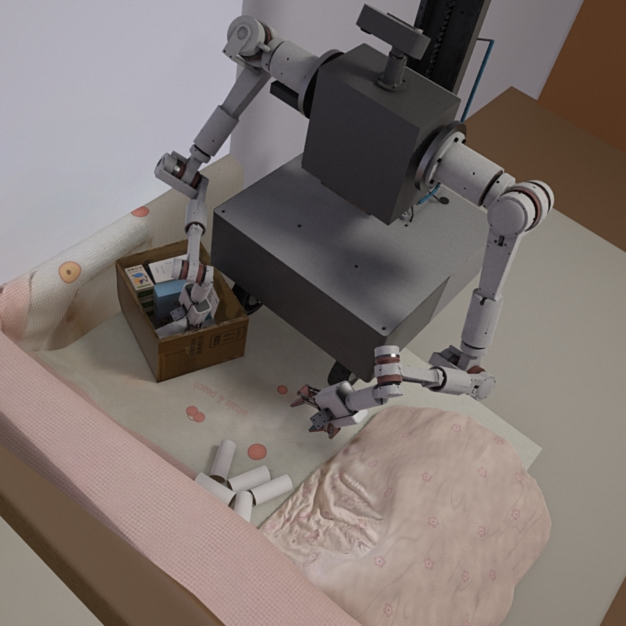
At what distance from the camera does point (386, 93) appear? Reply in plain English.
Point (386, 93) sits 1.52 m from the camera.

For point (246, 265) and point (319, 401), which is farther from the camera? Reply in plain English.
When point (246, 265) and point (319, 401) are compared by camera distance, the farther is point (246, 265).

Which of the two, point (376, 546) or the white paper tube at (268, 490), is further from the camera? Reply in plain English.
Between point (376, 546) and the white paper tube at (268, 490), the more distant from the lens is the white paper tube at (268, 490).

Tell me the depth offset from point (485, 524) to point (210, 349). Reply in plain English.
Along the optical axis, point (210, 349) lies beyond point (485, 524) by 0.28 m.

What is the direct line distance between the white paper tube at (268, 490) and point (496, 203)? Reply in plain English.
The Euclidean distance from the white paper tube at (268, 490) to point (496, 203) measures 0.87 m.

